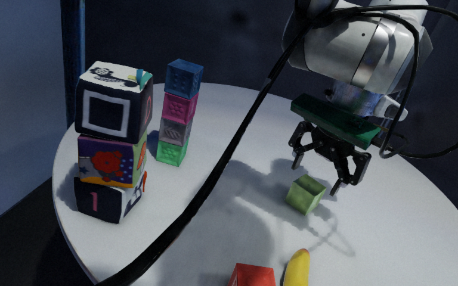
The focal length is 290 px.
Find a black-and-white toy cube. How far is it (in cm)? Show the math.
Position in the image: (127, 101)
Endpoints: (75, 94), (152, 109)
Apparent size = √((152 - 75)² + (109 - 94)²) = 78 px
True size ≈ 10.5 cm
Distance = focal length × true size / apparent size = 290 × 10.5 / 78 = 39.0 cm
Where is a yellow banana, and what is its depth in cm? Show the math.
Position in the image: (293, 274)
Endpoints: (286, 266), (309, 268)
Apparent size = √((309 - 286)² + (268 - 266)²) = 23 px
True size ≈ 3.5 cm
Distance = focal length × true size / apparent size = 290 × 3.5 / 23 = 44.1 cm
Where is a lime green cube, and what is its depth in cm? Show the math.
Position in the image: (303, 187)
Endpoints: (295, 208), (314, 179)
Apparent size = √((314 - 295)² + (208 - 179)²) = 35 px
True size ≈ 7.5 cm
Distance = focal length × true size / apparent size = 290 × 7.5 / 35 = 62.1 cm
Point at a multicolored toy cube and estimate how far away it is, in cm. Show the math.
Position in the image: (123, 165)
Endpoints: (78, 157), (146, 157)
Apparent size = 146 - 78 = 68 px
True size ≈ 10.2 cm
Distance = focal length × true size / apparent size = 290 × 10.2 / 68 = 43.5 cm
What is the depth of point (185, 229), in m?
0.492
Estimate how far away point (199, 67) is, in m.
0.565
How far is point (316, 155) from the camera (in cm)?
83.3
